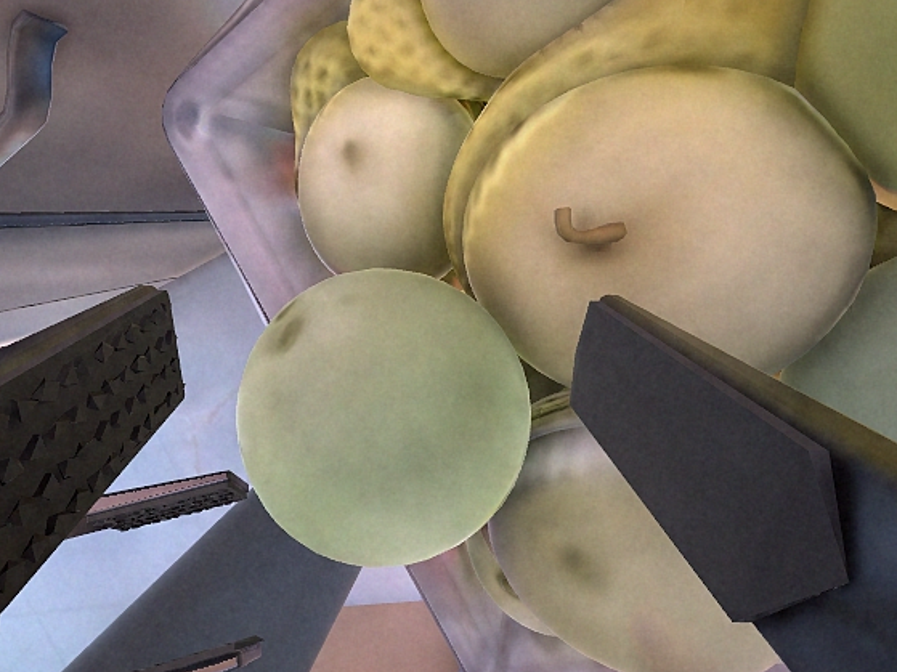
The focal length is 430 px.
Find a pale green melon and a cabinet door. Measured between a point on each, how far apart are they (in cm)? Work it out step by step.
Pale green melon: pixel (363, 421), depth ≈ 10.6 cm
Cabinet door: pixel (7, 271), depth ≈ 58.2 cm
Difference in the image plane ≈ 51.6 cm
Depth difference = 58.2 - 10.6 = 47.6 cm
Straight-line distance = √(difference in the image plane² + depth difference²) = √(51.6² + 47.6²) = 70.2 cm
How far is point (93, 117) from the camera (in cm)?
33.8
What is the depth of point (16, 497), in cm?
5.2
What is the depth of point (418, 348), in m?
0.113
